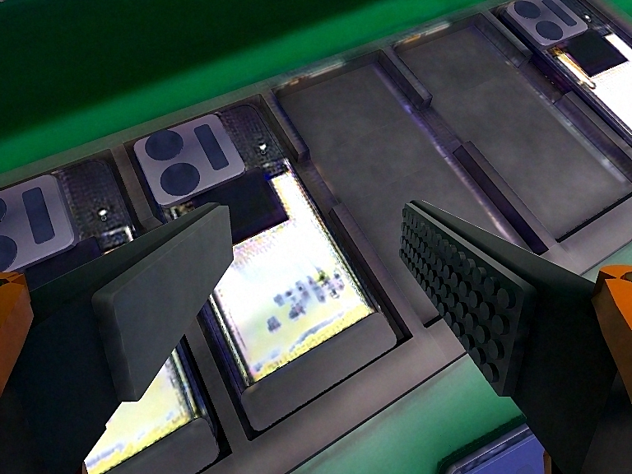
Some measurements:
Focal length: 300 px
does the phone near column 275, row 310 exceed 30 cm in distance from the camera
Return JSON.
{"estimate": false}
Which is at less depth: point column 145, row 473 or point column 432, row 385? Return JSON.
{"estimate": "point column 145, row 473"}
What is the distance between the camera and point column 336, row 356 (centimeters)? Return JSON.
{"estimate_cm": 14.0}
